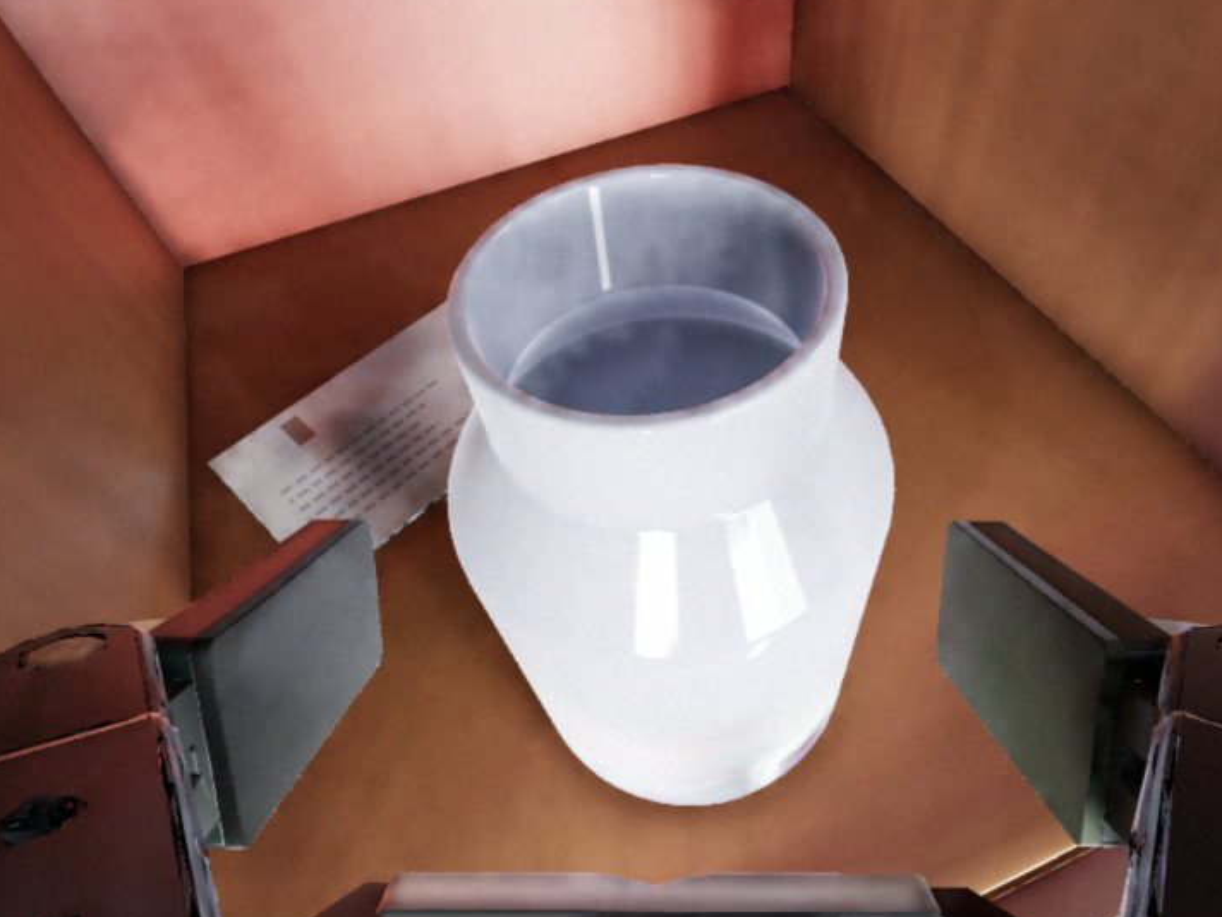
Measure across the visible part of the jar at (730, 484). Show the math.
True span ~ 8.1 cm
Edges: (448, 487), (893, 483)
Apparent span = sqrt((893 - 448)**2 + (487 - 483)**2) = 445 px
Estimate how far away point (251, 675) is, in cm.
7.3
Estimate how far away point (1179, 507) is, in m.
0.244
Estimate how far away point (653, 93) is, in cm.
39.9
